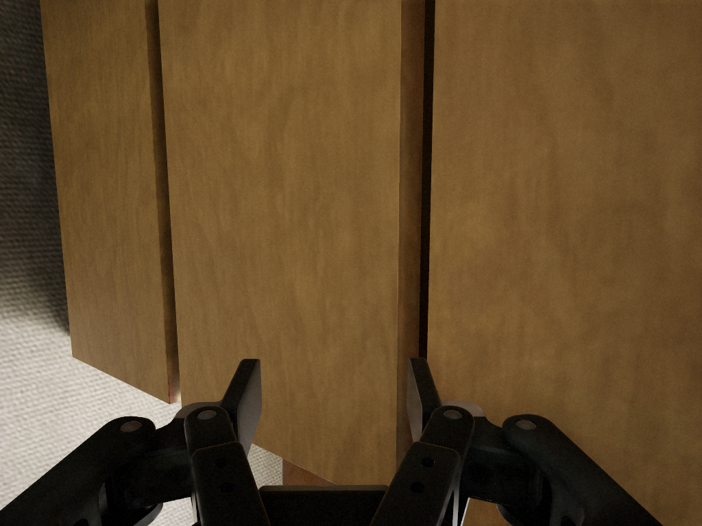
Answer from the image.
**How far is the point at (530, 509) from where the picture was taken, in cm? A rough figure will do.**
14 centimeters

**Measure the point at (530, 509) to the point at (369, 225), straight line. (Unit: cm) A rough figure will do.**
14 centimeters

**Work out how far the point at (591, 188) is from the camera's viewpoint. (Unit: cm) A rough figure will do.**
17 centimeters

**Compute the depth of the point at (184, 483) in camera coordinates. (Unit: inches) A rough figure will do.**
6 inches

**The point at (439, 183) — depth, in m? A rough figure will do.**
0.21 meters

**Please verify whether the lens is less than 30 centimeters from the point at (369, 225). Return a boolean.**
true

